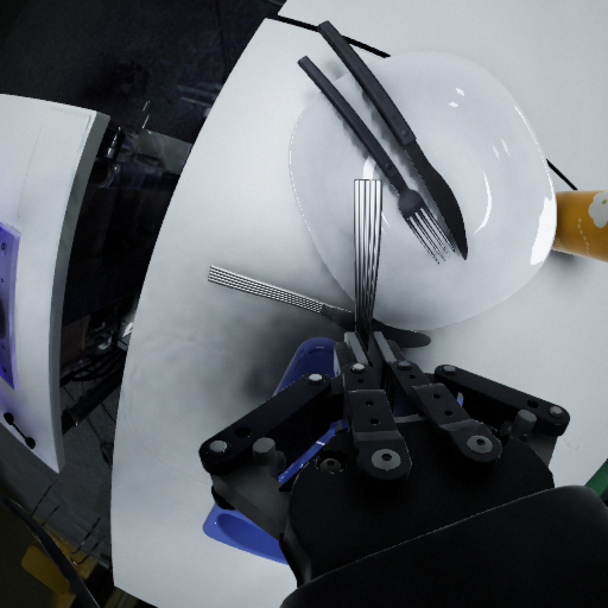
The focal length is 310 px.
### Estimate the distance between the camera and the ribbed fork at pixel x=369, y=214.
(A) 0.14 meters
(B) 0.07 meters
A

### Identify whichever of the spot at x=390, y=591 and the ribbed knife at pixel x=349, y=321 lies farther from the camera.
(A) the spot at x=390, y=591
(B) the ribbed knife at pixel x=349, y=321
B

### How far off is the spot at x=523, y=216 from whoever took this picture?
(A) 0.11 meters
(B) 0.21 meters
B

### Could you estimate how much farther the spot at x=600, y=437 is from the camera than the spot at x=290, y=192?
(A) 0.02 meters
(B) 0.04 meters
B

### how far between the ribbed knife at pixel x=349, y=321 and the ribbed fork at pixel x=369, y=214
(A) 0.06 meters
(B) 0.14 meters
B

